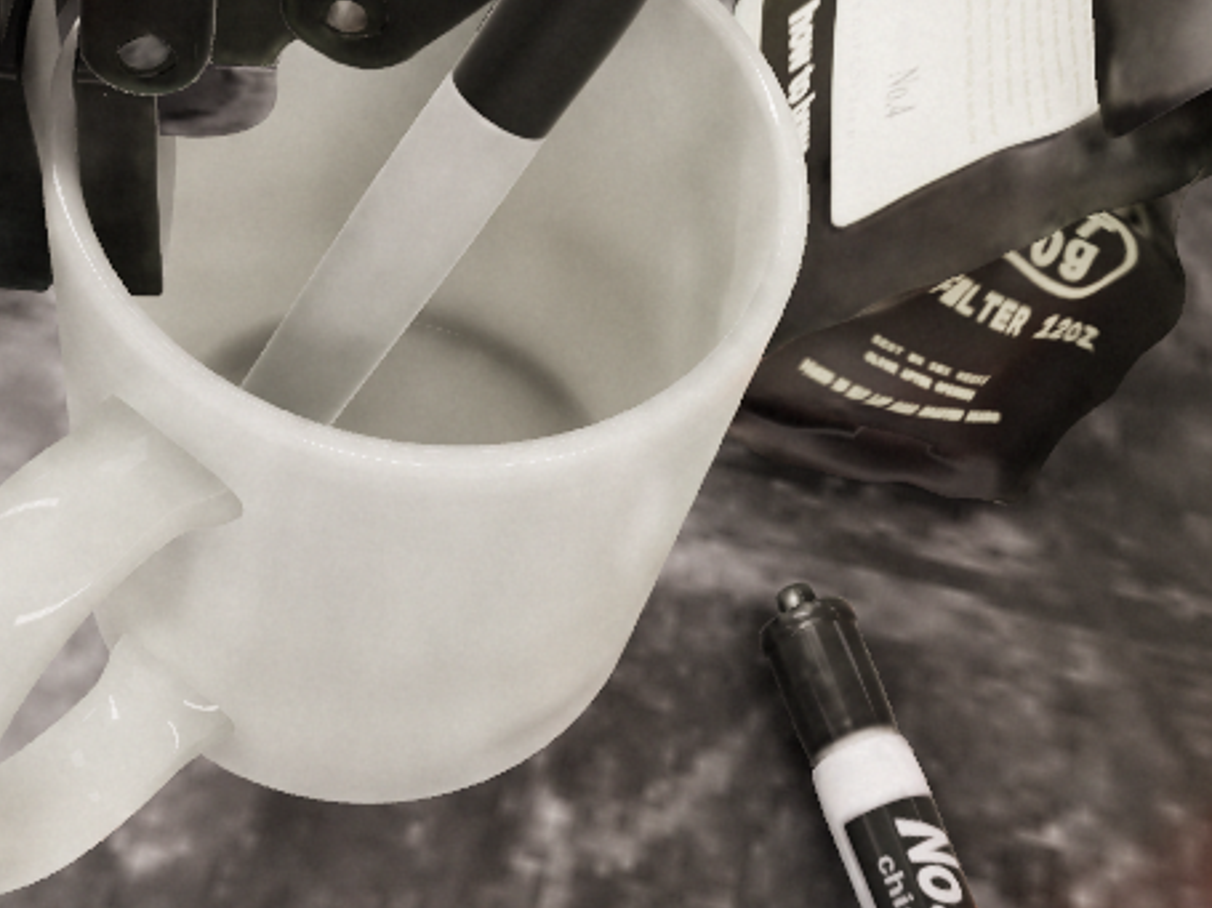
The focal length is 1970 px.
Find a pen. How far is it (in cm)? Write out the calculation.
Position in the image: (326, 360)
Edges: (343, 228), (433, 292)
Span in the image = sqrt((433 - 343)**2 + (292 - 228)**2) = 110 px
Actual span ~ 1.3 cm
Depth = focal length * actual span / span in the image = 1970 * 1.3 / 110 = 23.3 cm
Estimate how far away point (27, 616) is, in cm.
18.4
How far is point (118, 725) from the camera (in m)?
0.244
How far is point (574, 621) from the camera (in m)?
0.233
